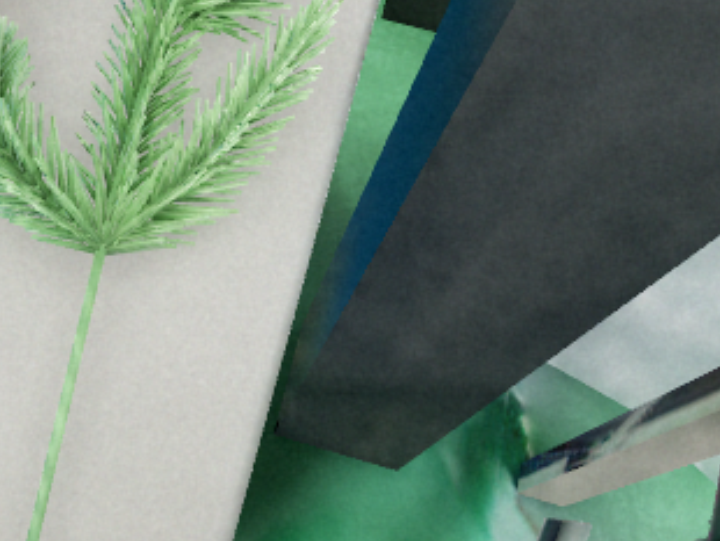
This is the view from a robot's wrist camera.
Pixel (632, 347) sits 78.6 cm from the camera.
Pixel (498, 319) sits 48.5 cm from the camera.
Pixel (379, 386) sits 60.6 cm from the camera.
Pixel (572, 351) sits 83.8 cm from the camera.
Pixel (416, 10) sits 110.8 cm from the camera.
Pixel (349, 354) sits 56.4 cm from the camera.
